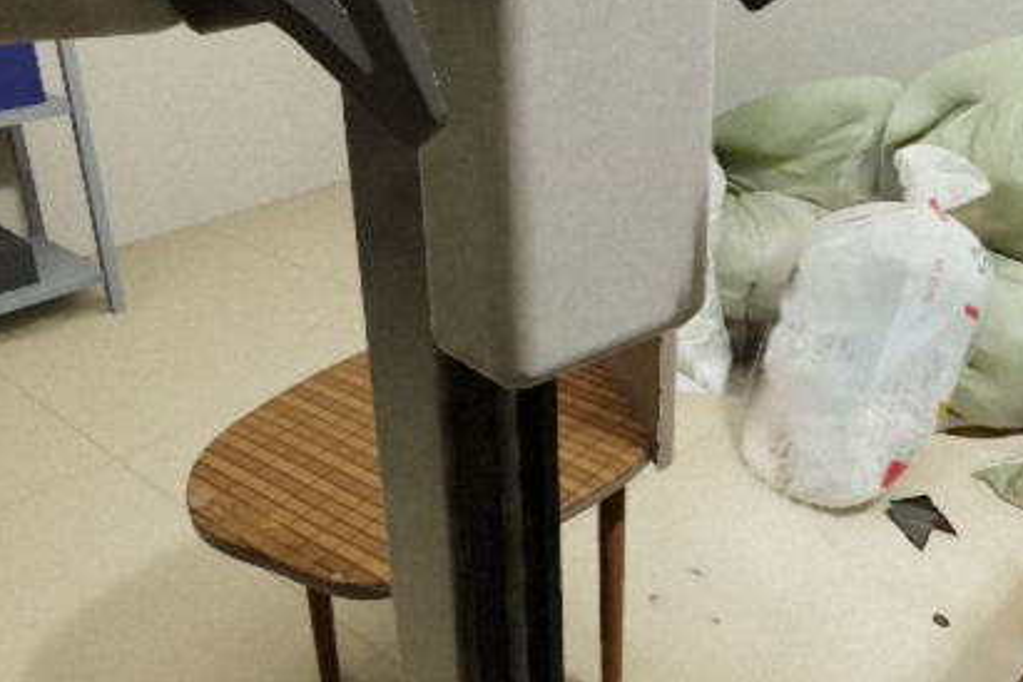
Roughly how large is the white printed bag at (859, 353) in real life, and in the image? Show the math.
Actual span ≈ 69.0 cm
Edge pixels: (791, 494), (956, 154)
Span in the image = sqrt((956 - 791)^2 + (494 - 154)^2) = 378 px
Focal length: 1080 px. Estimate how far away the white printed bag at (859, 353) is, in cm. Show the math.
Depth = focal length * actual span / span in the image = 1080 * 69.0 / 378 = 197.1 cm
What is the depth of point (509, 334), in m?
0.598
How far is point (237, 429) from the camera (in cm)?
132.9
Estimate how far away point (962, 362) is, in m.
1.896
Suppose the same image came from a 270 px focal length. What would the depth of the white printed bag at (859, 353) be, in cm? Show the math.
Depth = focal length * actual span / span in the image = 270 * 69.0 / 378 = 49.3 cm
